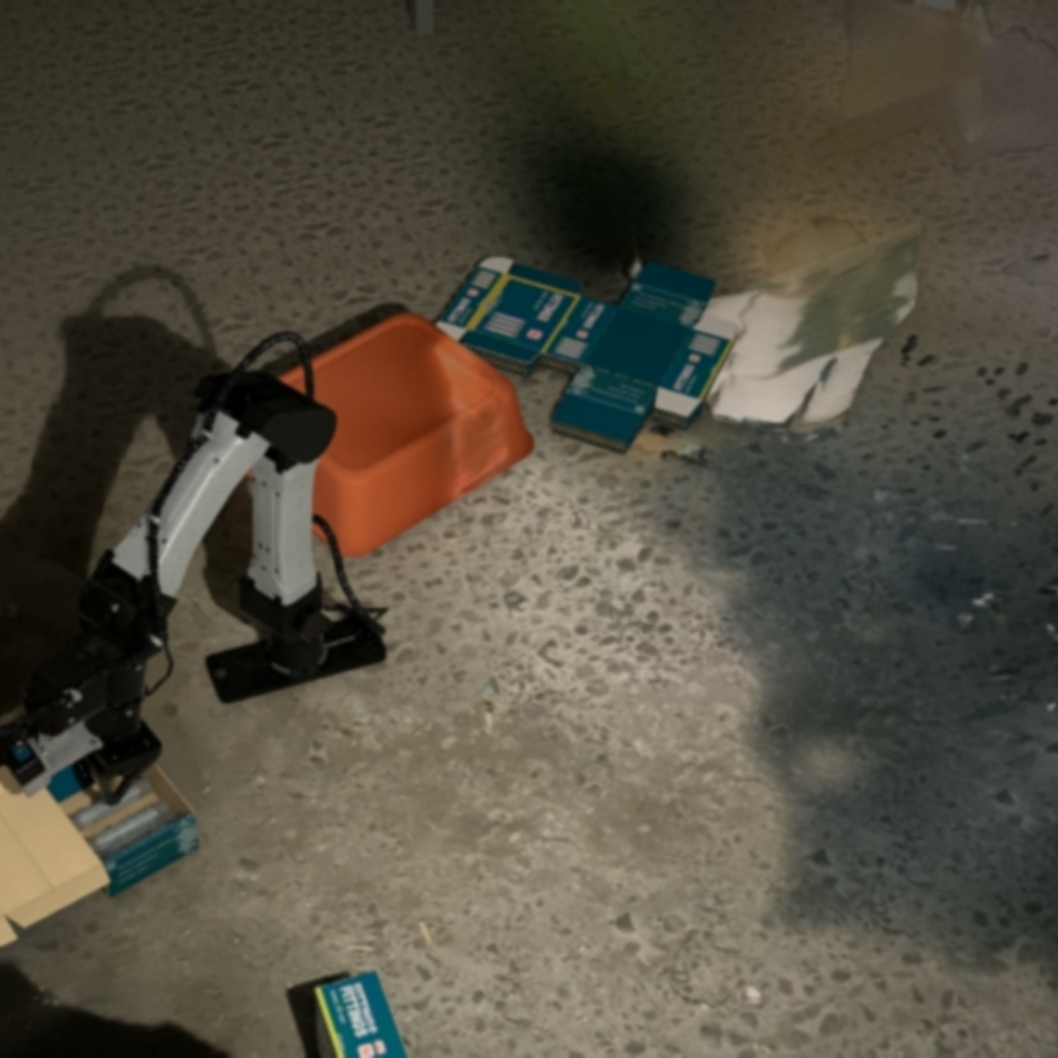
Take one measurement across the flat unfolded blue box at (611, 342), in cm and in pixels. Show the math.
Actual size ≈ 37.7 cm
Endpoints: (457, 295), (716, 374)
Size in pixels = √((716 - 457)² + (374 - 295)²) = 271 px
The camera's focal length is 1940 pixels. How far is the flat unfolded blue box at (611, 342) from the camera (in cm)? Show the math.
Distance from the camera = focal length · actual size / size in pixels = 1940 · 37.7 / 271 = 269.9 cm
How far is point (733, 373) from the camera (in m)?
2.603
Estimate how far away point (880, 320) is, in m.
2.713
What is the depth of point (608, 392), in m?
2.549
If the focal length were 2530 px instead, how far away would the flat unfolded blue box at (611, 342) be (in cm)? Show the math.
Distance from the camera = focal length · actual size / size in pixels = 2530 · 37.7 / 271 = 352.0 cm
